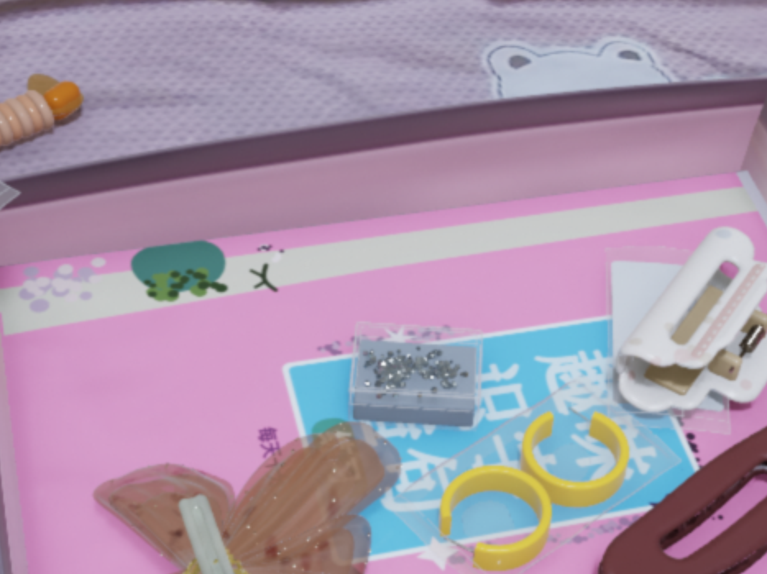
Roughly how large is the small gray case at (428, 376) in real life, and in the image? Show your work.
Real size ≈ 4.5 cm
Edges: (349, 372), (481, 380)
Size in the image = √((481 − 349)² + (380 − 372)²) = 132 px
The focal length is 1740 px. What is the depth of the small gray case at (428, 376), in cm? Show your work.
Depth = focal length × real size ÷ size in the image = 1740 × 4.5 ÷ 132 = 59.3 cm
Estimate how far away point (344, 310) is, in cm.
64.8
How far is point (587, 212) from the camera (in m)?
0.698
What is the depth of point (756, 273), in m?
0.633
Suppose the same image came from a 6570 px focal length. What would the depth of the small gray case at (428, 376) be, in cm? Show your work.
Depth = focal length × real size ÷ size in the image = 6570 × 4.5 ÷ 132 = 224.0 cm
